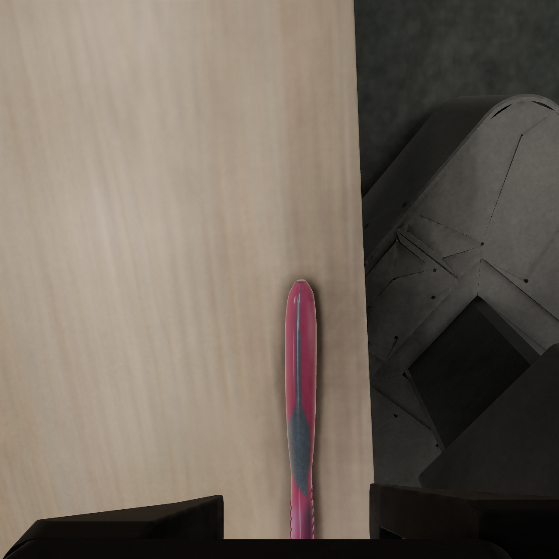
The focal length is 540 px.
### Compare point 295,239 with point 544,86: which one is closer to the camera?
Point 295,239, I think.

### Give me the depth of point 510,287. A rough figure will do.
59 cm.

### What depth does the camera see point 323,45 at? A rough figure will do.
Roughly 15 cm from the viewpoint.

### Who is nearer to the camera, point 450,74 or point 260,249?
That's point 260,249.

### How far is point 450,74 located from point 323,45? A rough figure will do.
Close to 67 cm.

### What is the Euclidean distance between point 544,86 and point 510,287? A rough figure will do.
roughly 34 cm

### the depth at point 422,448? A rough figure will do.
65 cm from the camera.

